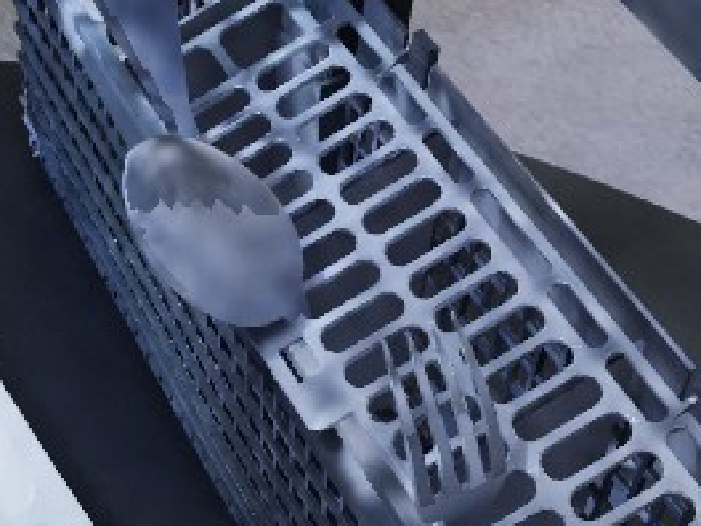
### How much more distant from the viewpoint is the grey dishwasher cutlery basket @ [290, 110] than the metal spoon @ [256, 269] in centimeters?
12.7

### How far does the camera sit from pixel [195, 59] in centimeters?
52.0

### I want to know how far pixel [442, 317] is from the camera. I need it in centimeters.
51.8

### Which is the more faraway one, pixel [346, 452] or pixel [195, 519]?
pixel [195, 519]

### Can you tell how far pixel [78, 147] is from the camera in centimeters?
58.2

### Give an estimate of the distance between pixel [195, 59] and the grey dishwasher cutlery basket @ [290, 110]. I need it in centimeters.
4.1

